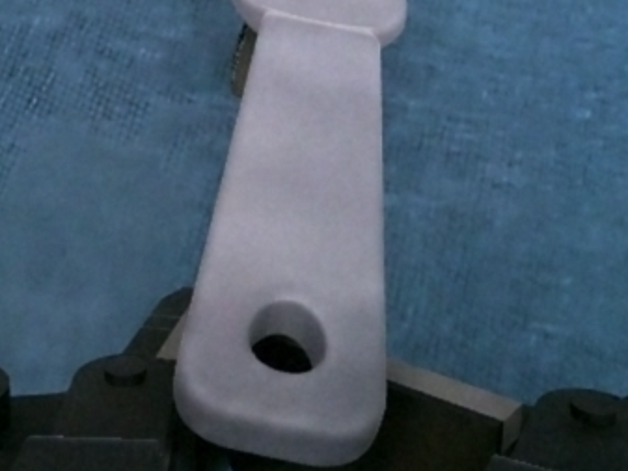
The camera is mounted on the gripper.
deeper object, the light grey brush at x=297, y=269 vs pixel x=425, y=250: pixel x=425, y=250
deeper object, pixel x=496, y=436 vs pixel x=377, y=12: pixel x=377, y=12
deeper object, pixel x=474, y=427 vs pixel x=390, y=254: pixel x=390, y=254
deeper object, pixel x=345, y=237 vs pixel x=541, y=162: pixel x=541, y=162
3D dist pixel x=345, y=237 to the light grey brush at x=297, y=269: 1.0 cm
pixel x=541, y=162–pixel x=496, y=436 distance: 18.4 cm
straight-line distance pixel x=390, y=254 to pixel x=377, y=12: 8.9 cm
